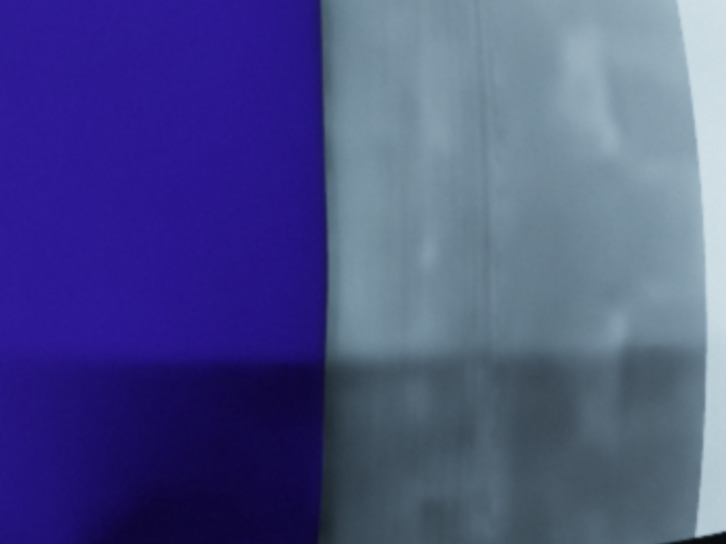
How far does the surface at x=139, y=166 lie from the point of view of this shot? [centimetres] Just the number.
9.3
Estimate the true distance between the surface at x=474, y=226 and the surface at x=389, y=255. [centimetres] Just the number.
1.4
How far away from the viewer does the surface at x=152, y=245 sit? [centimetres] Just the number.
9.3
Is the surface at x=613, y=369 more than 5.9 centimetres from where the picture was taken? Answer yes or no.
yes
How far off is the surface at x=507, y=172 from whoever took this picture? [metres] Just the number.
0.106
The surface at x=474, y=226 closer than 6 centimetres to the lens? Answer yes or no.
no
